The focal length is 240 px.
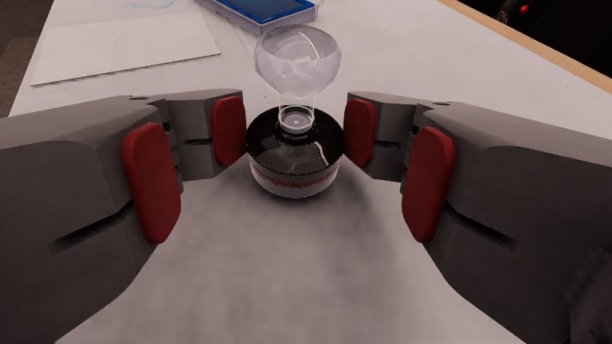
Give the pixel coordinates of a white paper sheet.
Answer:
(133, 52)

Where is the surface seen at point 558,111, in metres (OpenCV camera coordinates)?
(0.222, -0.054, 0.215)

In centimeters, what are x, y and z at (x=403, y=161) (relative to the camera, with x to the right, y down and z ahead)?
(4.1, -0.5, 10.3)

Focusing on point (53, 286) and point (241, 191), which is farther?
point (241, 191)

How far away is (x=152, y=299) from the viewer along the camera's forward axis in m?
0.108

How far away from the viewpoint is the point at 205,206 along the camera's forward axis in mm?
137

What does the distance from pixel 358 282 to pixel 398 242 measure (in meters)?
0.032

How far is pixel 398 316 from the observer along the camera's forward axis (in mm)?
110

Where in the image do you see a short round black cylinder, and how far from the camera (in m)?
(308,189), 0.126 m

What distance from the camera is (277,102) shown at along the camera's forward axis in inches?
7.77

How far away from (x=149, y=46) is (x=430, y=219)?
0.283 metres

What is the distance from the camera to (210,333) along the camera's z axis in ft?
0.334

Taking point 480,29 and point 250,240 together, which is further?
point 480,29

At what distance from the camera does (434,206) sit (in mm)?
60

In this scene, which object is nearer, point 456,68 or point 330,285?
point 330,285

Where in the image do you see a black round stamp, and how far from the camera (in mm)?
[292, 64], 83 mm

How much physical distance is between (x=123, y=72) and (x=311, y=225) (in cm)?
20.9

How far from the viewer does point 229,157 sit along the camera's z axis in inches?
4.56

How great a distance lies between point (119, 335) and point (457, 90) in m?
0.287

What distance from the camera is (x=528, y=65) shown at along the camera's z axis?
0.263 metres
